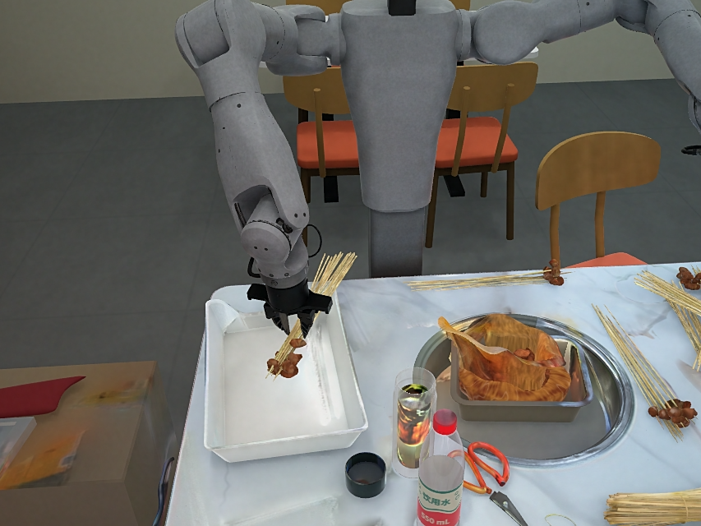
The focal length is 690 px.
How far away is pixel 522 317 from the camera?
1404 millimetres

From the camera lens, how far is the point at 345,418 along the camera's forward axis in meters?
1.19

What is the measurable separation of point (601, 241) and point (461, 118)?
0.77 m

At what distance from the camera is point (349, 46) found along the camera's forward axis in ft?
4.18

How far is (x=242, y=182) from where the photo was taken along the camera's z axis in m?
0.99

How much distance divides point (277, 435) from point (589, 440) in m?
0.56

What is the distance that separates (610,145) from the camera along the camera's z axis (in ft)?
6.50

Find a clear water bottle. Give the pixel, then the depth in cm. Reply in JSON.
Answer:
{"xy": [441, 472], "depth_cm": 89.6}

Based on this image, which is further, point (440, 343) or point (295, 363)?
point (440, 343)

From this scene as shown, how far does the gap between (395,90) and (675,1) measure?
526 millimetres

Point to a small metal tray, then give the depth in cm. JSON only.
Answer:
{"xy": [574, 368], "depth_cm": 131.8}

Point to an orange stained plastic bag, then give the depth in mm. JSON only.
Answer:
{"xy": [479, 377], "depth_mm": 1294}

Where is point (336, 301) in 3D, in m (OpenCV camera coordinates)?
(-0.028, 0.076, 1.357)

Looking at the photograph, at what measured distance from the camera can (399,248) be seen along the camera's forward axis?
1.54 metres

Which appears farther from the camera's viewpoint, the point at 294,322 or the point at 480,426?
the point at 294,322

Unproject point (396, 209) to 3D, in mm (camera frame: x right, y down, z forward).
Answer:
(99, -115, 1470)

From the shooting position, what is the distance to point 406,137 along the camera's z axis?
1375mm

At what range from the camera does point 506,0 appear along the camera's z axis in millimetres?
1266

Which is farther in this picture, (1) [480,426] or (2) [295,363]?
(1) [480,426]

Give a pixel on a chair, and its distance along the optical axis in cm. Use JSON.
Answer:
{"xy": [616, 163], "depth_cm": 201.1}

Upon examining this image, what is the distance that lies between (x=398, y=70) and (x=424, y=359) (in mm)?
553
